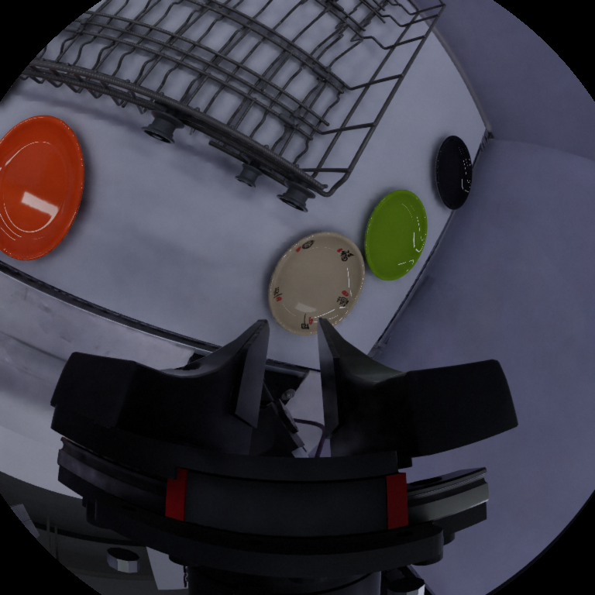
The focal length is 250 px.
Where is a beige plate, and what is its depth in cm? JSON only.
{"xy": [329, 269], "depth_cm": 34.4}
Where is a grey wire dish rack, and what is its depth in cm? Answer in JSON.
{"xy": [163, 126], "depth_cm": 12.1}
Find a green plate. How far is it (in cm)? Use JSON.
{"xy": [387, 229], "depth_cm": 36.2}
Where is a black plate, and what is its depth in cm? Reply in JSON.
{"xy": [448, 164], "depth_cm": 36.7}
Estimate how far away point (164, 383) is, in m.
0.041
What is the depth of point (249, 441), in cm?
10.6
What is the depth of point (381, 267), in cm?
38.5
